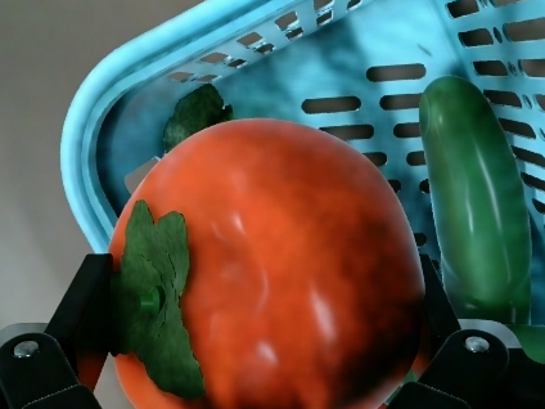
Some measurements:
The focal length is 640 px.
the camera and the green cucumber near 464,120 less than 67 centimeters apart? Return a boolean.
true
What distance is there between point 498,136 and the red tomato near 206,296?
23.4 centimeters
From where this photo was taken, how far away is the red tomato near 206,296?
13.6 centimeters
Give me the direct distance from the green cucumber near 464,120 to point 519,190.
4.8 centimeters
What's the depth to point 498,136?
32.4 centimeters
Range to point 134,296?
16.1 centimeters
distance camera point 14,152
38.2 centimeters
